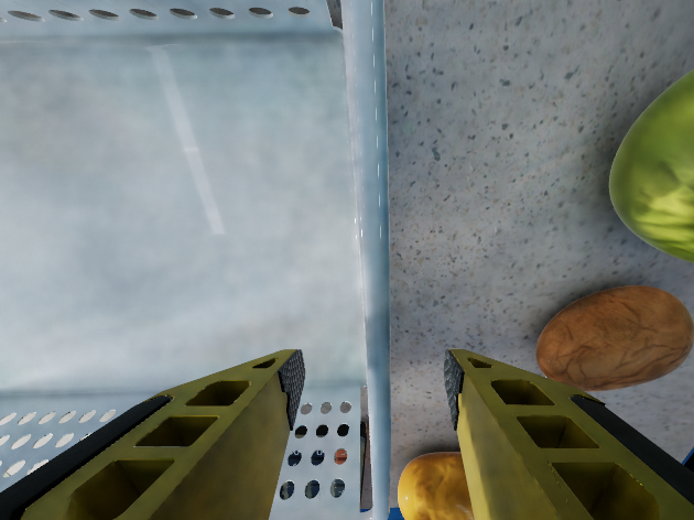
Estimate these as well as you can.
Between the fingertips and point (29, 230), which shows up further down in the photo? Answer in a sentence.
In the photo, the fingertips appear further down.
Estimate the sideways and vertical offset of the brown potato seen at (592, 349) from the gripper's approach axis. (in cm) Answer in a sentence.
Move the gripper 12.9 cm to the right and 4.5 cm down.
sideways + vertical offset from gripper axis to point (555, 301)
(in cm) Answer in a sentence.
Aligning the claw with point (555, 301) in the gripper's frame takes 12.8 cm to the right and 3.6 cm down.
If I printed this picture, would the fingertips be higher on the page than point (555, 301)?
No.
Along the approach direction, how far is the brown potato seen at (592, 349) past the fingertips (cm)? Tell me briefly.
5.2 cm or so.
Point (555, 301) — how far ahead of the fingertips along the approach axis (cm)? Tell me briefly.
Close to 8.9 cm.
